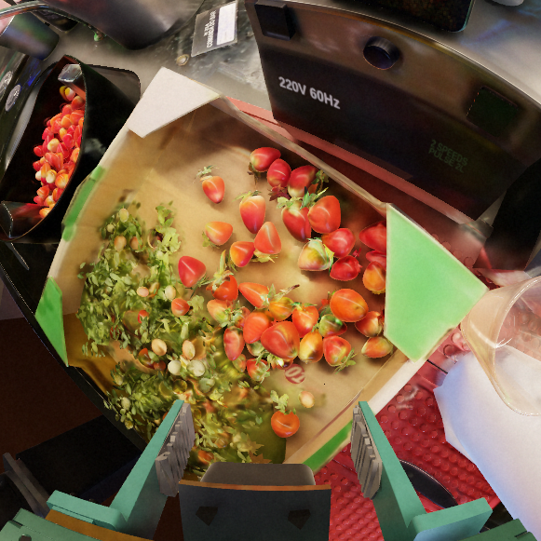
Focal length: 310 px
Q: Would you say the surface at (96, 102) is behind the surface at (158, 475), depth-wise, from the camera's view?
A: Yes
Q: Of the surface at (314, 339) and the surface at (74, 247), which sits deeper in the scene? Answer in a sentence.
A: That would be the surface at (74, 247).
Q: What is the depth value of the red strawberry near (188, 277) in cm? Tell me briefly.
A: Roughly 27.5 cm.
